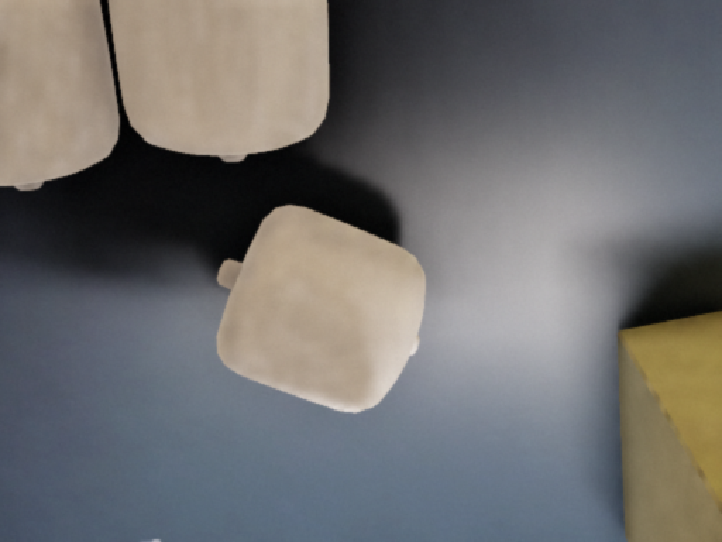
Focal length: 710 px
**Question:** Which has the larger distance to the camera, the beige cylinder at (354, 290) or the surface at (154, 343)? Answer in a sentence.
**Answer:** For the beige cylinder at (354, 290) versus the surface at (154, 343), the deeper object is the surface at (154, 343).

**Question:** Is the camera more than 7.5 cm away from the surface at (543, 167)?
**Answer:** yes

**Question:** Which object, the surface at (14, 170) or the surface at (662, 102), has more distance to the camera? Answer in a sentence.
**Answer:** Measured from the camera, the farther of the surface at (14, 170) and the surface at (662, 102) is the surface at (662, 102).

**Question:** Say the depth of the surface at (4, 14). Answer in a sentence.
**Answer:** The estimated depth of the surface at (4, 14) from the camera is 9.8 cm.

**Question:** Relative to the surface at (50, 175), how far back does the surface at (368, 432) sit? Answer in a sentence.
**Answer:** The surface at (368, 432) is more remote from the camera than the surface at (50, 175) by 5.6 cm.

